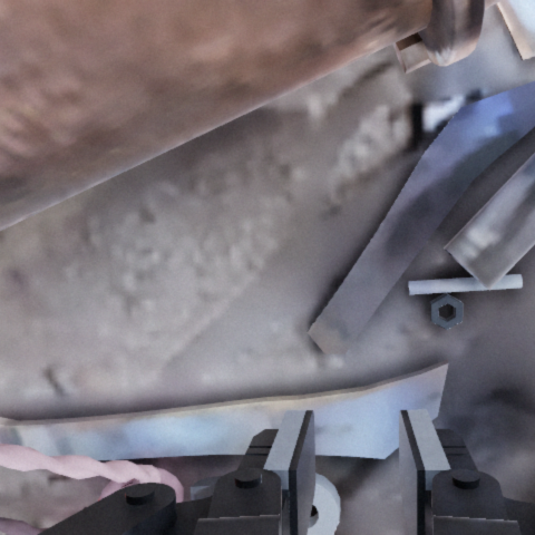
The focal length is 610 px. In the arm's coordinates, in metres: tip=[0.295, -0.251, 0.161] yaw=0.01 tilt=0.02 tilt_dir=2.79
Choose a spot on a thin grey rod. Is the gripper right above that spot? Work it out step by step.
Thin grey rod: at (446, 287)
Where the gripper would land: (362, 336)
Error right in the picture ≈ 0.037 m
Error up in the picture ≈ 0.025 m
Picture right, in the arm's axes = (cos(yaw), sin(yaw)) = (cos(0.01), sin(0.01)) = (1.000, 0.010)
Picture up, in the arm's axes = (-sin(yaw), cos(yaw)) = (-0.010, 1.000)
Move = error right · picture right + error up · picture up = 0.037 · (1.000, 0.010) + 0.025 · (-0.010, 1.000) = (0.037, 0.025) m
New position = tip + move = (0.295, -0.251) + (0.037, 0.025) = (0.332, -0.226) m
Distance to move = √(0.037² + 0.025²) = 0.045 m
Lined up (within 0.02 m)? 0.045 ≥ 0.02, so no
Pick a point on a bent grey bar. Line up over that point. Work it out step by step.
Bent grey bar: at (410, 211)
Where the gripper would land: (362, 336)
Error right in the picture ≈ 0.022 m
Error up in the picture ≈ 0.058 m
Picture right, in the arm's axes = (cos(yaw), sin(yaw)) = (cos(0.01), sin(0.01)) = (1.000, 0.010)
Picture up, in the arm's axes = (-sin(yaw), cos(yaw)) = (-0.010, 1.000)
Move = error right · picture right + error up · picture up = 0.022 · (1.000, 0.010) + 0.058 · (-0.010, 1.000) = (0.021, 0.058) m
New position = tip + move = (0.295, -0.251) + (0.021, 0.058) = (0.316, -0.193) m
Distance to move = √(0.021² + 0.058²) = 0.062 m
Lined up before moving (within 0.02 m)? 0.062 ≥ 0.02, so no
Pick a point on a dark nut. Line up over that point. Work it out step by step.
Dark nut: at (457, 307)
Where the gripper would land: (362, 336)
Error right in the picture ≈ 0.042 m
Error up in the picture ≈ 0.016 m
Picture right, in the arm's axes = (cos(yaw), sin(yaw)) = (cos(0.01), sin(0.01)) = (1.000, 0.010)
Picture up, in the arm's axes = (-sin(yaw), cos(yaw)) = (-0.010, 1.000)
Move = error right · picture right + error up · picture up = 0.042 · (1.000, 0.010) + 0.016 · (-0.010, 1.000) = (0.042, 0.016) m
New position = tip + move = (0.295, -0.251) + (0.042, 0.016) = (0.337, -0.235) m
Distance to move = √(0.042² + 0.016²) = 0.045 m
Lined up before moving (within 0.02 m)? 0.045 ≥ 0.02, so no
